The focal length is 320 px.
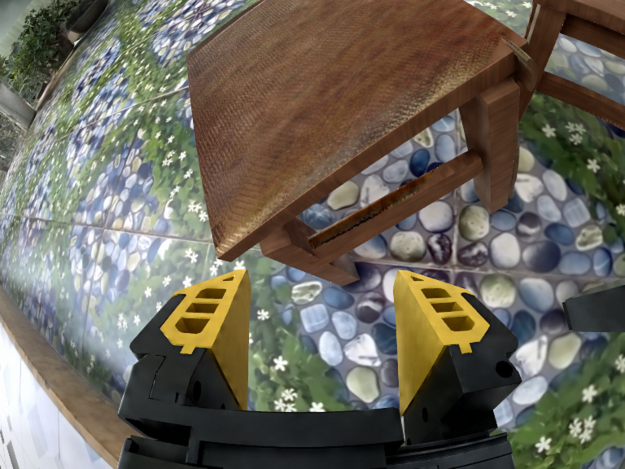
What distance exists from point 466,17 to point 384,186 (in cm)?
30.0

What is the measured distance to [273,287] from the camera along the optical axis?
0.48m

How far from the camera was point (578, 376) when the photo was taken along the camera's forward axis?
27.4cm

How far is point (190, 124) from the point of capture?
67.9 centimetres

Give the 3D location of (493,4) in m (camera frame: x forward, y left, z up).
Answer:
(0.458, -0.376, 0.477)

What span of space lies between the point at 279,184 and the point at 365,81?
8.9cm

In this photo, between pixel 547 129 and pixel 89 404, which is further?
pixel 89 404

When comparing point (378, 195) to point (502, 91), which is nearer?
point (502, 91)

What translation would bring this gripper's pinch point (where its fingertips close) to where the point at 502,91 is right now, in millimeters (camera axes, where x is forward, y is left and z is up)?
(14, -115, 112)

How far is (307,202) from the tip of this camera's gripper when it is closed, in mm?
69

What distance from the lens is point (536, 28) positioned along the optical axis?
0.22m

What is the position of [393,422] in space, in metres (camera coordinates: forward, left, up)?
(0.060, -0.018, -0.042)

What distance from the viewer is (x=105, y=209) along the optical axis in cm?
74.2

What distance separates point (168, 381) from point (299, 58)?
0.23 m

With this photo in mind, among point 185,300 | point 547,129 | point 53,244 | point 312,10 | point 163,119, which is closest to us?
point 185,300

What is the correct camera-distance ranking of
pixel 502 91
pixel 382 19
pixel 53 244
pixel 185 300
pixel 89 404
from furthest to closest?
1. pixel 53 244
2. pixel 89 404
3. pixel 382 19
4. pixel 502 91
5. pixel 185 300

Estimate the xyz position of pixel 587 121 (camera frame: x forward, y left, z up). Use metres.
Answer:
(0.342, -0.432, 0.177)

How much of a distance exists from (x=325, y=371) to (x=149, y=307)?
388 mm

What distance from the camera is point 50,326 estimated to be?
75.4 centimetres

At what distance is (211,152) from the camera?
0.793 feet

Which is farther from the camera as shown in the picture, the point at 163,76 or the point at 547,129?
the point at 163,76

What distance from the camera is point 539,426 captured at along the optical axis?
0.908ft

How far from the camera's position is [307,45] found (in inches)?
8.71

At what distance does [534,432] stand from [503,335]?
368 mm

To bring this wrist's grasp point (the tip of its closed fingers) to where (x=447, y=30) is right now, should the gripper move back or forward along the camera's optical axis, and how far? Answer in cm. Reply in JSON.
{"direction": "forward", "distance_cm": 2.0}

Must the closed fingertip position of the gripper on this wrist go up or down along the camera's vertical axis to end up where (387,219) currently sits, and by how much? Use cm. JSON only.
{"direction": "up", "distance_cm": 3.5}

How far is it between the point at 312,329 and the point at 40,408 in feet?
2.34
